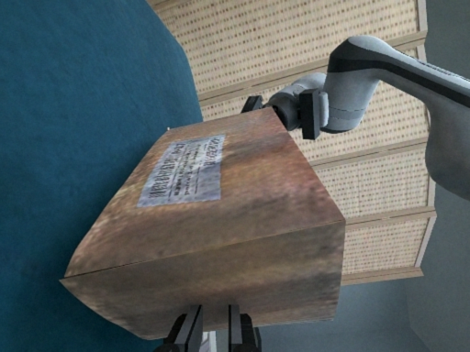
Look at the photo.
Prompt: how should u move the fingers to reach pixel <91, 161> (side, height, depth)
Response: To get to pixel <91, 161>: 12.9cm left, 11.4cm up and 6.1cm forward.

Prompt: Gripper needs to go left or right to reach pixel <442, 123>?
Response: Right, I think.

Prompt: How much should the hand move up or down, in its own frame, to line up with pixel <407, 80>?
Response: The TCP, moving up or down in gripper coordinates to center on pixel <407, 80>, needs to go 25.9cm up.

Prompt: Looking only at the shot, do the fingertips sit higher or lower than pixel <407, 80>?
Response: In the shot, the fingertips appear lower than pixel <407, 80>.

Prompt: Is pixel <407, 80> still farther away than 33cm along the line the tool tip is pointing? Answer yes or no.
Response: no

